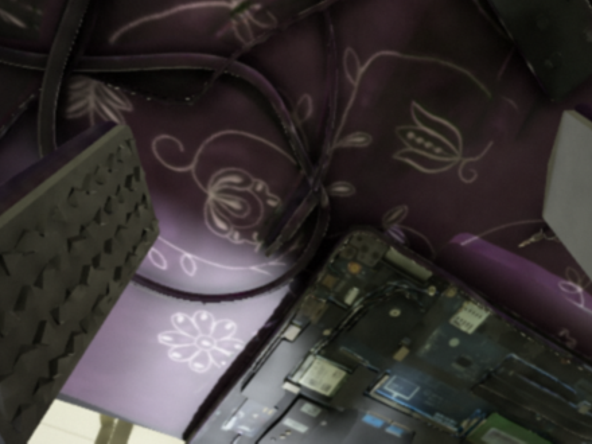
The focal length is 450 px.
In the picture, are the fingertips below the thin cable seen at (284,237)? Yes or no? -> No
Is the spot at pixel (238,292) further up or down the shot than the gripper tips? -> Down
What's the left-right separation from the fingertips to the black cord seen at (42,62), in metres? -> Left 0.131 m
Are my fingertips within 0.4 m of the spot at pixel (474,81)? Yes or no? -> Yes
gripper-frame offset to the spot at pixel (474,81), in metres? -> Right 0.063 m, down 0.015 m, forward 0.132 m
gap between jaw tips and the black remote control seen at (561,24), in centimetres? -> 16.0 cm
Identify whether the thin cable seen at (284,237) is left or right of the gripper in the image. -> Left
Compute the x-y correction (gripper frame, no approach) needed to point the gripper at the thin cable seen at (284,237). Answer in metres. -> Left 0.033 m, down 0.089 m
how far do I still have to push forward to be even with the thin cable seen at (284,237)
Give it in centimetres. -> 11.2 cm
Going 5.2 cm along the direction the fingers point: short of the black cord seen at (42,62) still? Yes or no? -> Yes
